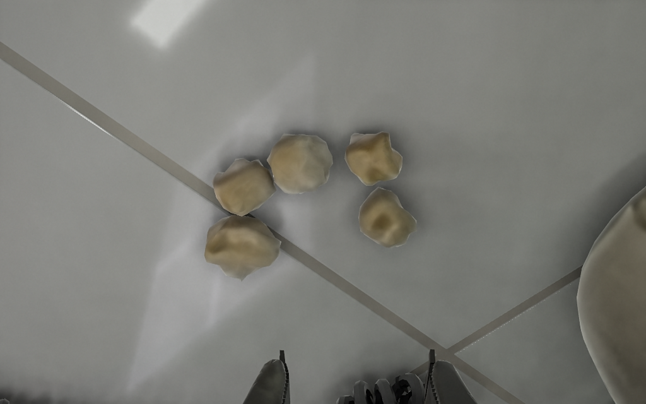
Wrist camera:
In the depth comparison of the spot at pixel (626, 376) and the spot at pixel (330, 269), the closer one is the spot at pixel (626, 376).
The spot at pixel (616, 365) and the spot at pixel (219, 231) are 9 centimetres apart.
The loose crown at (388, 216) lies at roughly 16 centimetres from the camera.
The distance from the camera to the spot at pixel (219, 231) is 16 centimetres.
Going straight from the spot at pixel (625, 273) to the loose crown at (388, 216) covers 5 centimetres.
